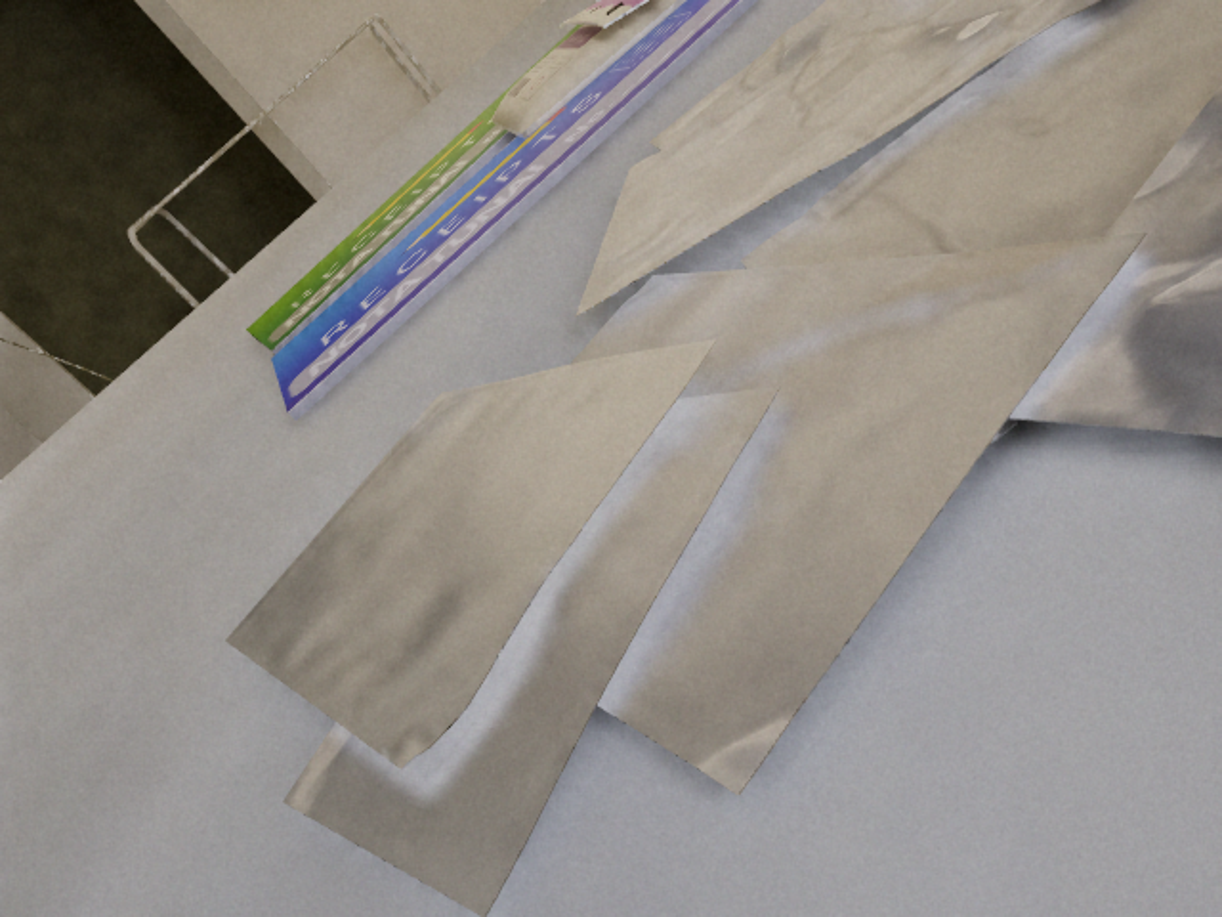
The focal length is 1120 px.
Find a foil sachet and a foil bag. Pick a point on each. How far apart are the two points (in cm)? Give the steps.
Foil sachet: at (923, 69), depth ≈ 21.3 cm
Foil bag: at (455, 499), depth ≈ 20.5 cm
Difference in the image plane ≈ 12.0 cm
Depth difference = 21.3 - 20.5 = 0.8 cm
Straight-line distance = √(difference in the image plane² + depth difference²) = √(12.0² + 0.8²) = 12.0 cm
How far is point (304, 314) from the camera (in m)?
0.453
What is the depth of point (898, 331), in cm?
14.9
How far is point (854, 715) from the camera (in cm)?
11.1
